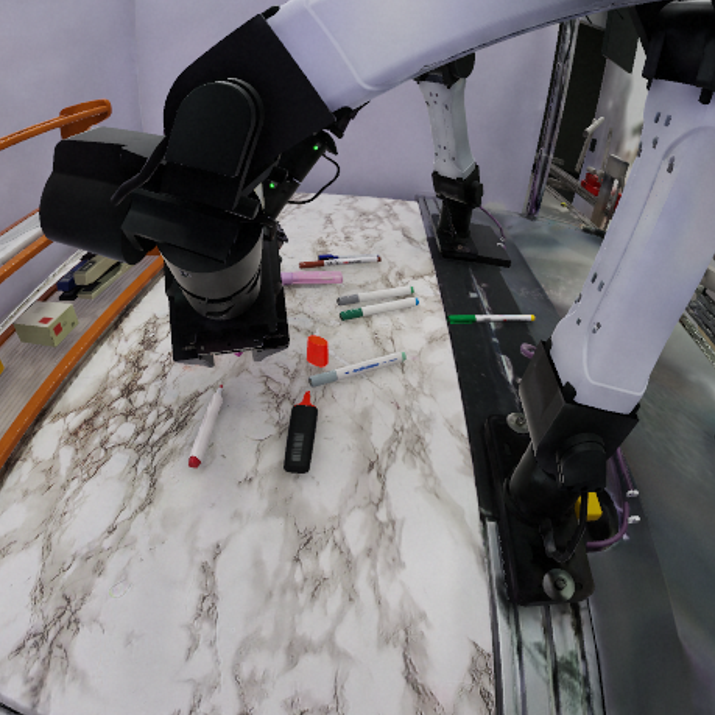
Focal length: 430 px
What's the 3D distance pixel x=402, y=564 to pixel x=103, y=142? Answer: Roughly 352 mm.
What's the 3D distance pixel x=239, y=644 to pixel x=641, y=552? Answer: Roughly 374 mm.
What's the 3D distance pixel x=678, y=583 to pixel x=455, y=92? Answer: Roughly 686 mm.
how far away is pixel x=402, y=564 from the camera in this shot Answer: Roughly 313 mm.
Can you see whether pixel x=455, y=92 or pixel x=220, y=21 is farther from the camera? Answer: Pixel x=220, y=21.
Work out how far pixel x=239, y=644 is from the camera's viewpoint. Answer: Roughly 249 mm.
